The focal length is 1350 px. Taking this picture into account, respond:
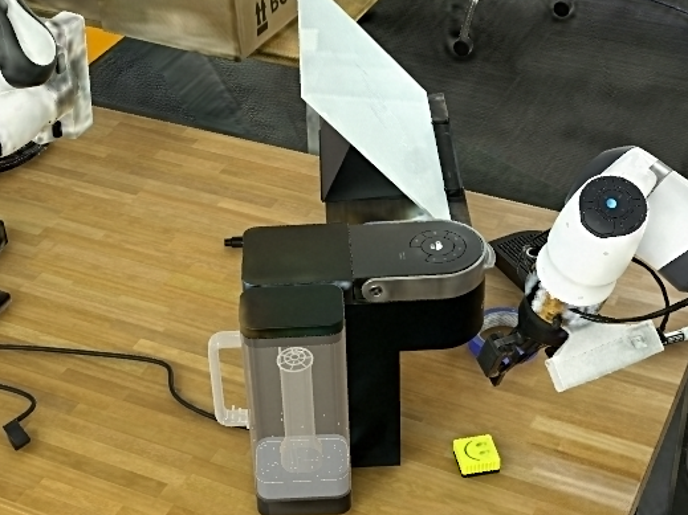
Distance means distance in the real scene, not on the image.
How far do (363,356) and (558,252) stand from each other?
13.56 inches

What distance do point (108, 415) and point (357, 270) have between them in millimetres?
478

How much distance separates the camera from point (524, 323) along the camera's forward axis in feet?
5.011

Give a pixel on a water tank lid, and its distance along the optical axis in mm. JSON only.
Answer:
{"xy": [320, 317], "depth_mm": 1528}

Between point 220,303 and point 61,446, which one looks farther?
point 220,303

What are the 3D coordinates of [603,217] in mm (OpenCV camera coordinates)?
(259, -40, 1354)

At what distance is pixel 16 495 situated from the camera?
68.71 inches

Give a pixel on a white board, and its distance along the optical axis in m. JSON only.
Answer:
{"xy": [363, 137], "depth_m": 1.774}

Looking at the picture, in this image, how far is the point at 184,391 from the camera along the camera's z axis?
189.8 cm

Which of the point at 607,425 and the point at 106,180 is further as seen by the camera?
the point at 106,180

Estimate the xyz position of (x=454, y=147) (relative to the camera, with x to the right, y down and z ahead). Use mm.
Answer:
(163, -163, 2003)

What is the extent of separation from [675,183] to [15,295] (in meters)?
1.090

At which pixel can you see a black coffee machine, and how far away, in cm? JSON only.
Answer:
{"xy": [432, 261], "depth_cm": 160.7}

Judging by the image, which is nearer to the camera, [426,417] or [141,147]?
[426,417]

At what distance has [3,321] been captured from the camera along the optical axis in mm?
2037

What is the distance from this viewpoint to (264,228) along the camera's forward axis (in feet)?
5.487

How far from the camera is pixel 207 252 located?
2.163 meters

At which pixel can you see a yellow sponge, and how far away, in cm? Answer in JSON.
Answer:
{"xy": [480, 456], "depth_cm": 174.8}

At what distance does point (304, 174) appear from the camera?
7.673ft

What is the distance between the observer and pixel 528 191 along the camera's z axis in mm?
3592

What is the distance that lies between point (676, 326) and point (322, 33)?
0.666m
